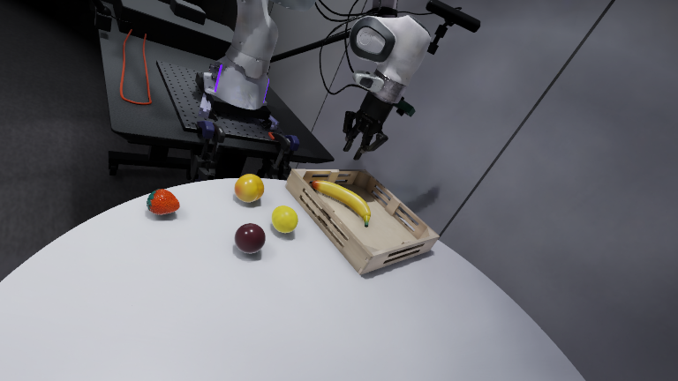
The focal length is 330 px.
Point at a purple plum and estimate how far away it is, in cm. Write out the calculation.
Pixel: (247, 232)
Opposite edges: (234, 238), (265, 238)
Size in the image = 265 - 234 = 31 px
Real size ≈ 5.2 cm
Distance from the camera = focal length * real size / size in the image = 330 * 5.2 / 31 = 55.4 cm
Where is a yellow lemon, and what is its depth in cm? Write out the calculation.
Pixel: (281, 214)
Opposite edges: (271, 219), (298, 219)
Size in the image = 298 - 271 = 27 px
Real size ≈ 5.3 cm
Distance from the camera = focal length * real size / size in the image = 330 * 5.3 / 27 = 64.8 cm
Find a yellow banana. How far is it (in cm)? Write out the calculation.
Pixel: (358, 205)
Opposite edges: (321, 180), (369, 217)
Size in the image = sqrt((369 - 321)^2 + (217 - 180)^2) = 61 px
Real size ≈ 15.5 cm
Distance from the camera = focal length * real size / size in the image = 330 * 15.5 / 61 = 83.9 cm
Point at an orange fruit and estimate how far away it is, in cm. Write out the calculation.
Pixel: (251, 182)
Opposite edges: (234, 187), (263, 187)
Size in the image = 263 - 234 = 29 px
Real size ≈ 6.0 cm
Distance from the camera = focal length * real size / size in the image = 330 * 6.0 / 29 = 68.3 cm
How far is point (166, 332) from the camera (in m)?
0.41
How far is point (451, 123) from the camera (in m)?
1.49
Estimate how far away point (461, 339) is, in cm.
62.8
